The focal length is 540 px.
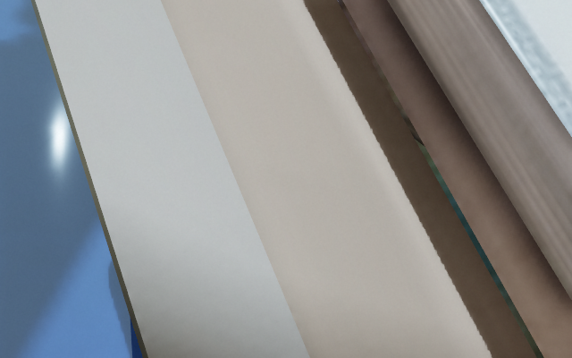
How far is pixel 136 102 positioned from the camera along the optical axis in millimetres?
71

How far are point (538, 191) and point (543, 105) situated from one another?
0.015 meters

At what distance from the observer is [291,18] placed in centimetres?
9.6

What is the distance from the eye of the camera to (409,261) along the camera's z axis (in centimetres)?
8.0

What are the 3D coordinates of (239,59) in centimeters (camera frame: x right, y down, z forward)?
(-0.7, -1.9, 8.6)

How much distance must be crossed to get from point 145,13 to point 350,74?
0.036 meters

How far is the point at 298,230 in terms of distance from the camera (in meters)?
0.075

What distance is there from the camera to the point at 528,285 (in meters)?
0.084

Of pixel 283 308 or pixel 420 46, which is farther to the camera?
pixel 420 46

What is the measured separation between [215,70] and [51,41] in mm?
24

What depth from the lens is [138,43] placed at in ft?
0.252

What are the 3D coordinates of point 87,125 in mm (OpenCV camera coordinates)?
(-24, -6, 64)

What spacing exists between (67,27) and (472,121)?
6.2cm

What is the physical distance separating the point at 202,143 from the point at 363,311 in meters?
0.031

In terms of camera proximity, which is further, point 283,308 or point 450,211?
point 450,211

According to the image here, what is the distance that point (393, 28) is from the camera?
0.333 ft

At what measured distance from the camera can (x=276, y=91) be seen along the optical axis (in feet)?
0.281

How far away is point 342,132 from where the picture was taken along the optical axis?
0.286ft

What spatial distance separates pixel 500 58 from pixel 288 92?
32mm

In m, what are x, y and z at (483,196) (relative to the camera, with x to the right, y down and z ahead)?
(0.033, 0.003, 0.090)
